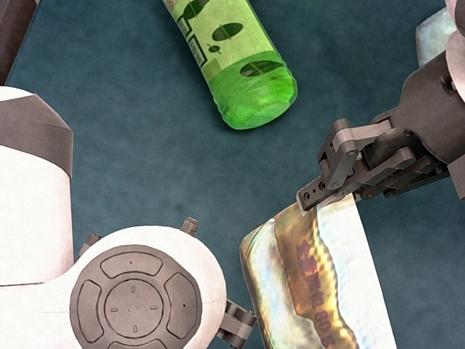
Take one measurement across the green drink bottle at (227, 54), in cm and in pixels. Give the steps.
Real size ≈ 5.9 cm
Endpoints: (200, 68), (267, 34)
Size in the image = √((267 − 200)² + (68 − 34)²) = 75 px
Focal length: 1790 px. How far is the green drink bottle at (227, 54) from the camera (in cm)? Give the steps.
Distance = focal length × real size ÷ size in the image = 1790 × 5.9 ÷ 75 = 140.8 cm
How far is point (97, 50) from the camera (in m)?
1.467
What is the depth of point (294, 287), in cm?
128.6
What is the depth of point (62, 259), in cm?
101.7
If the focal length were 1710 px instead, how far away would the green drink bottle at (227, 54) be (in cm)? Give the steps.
Distance = focal length × real size ÷ size in the image = 1710 × 5.9 ÷ 75 = 134.5 cm
